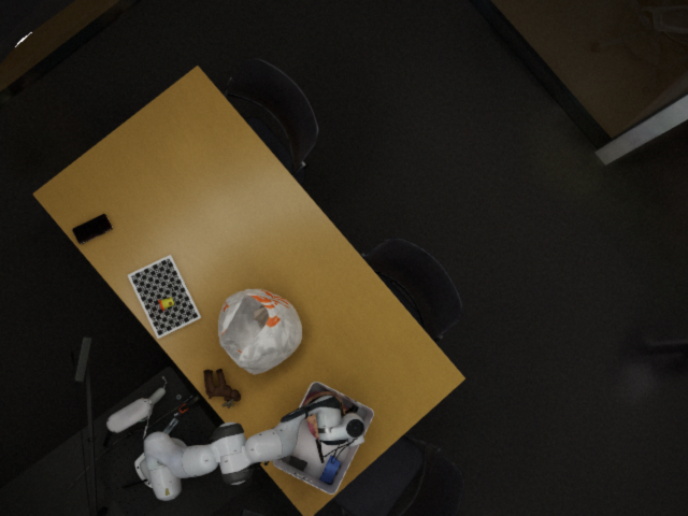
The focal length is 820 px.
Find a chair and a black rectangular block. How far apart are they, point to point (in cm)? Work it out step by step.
Chair: at (298, 130), depth ≈ 363.6 cm
Black rectangular block: at (85, 229), depth ≈ 349.0 cm
Offset in the image plane ≈ 99.9 cm
Depth offset = 363.6 - 349.0 = 14.6 cm
Distance = sqrt(offset in the image plane^2 + depth offset^2) = sqrt(99.9^2 + 14.6^2) = 101.0 cm
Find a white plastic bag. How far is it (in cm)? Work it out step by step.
Location: (253, 348)
Edge pixels: (231, 295), (284, 359)
Size in pixels = sqrt((284 - 231)^2 + (359 - 295)^2) = 83 px
Physical size ≈ 34.0 cm
Depth = focal length * physical size / size in pixels = 820 * 34.0 / 83 = 335.9 cm
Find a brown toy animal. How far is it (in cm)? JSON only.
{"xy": [219, 390], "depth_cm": 342.7}
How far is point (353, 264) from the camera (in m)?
3.585
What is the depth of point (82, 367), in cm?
310.4
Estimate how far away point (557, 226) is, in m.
4.727
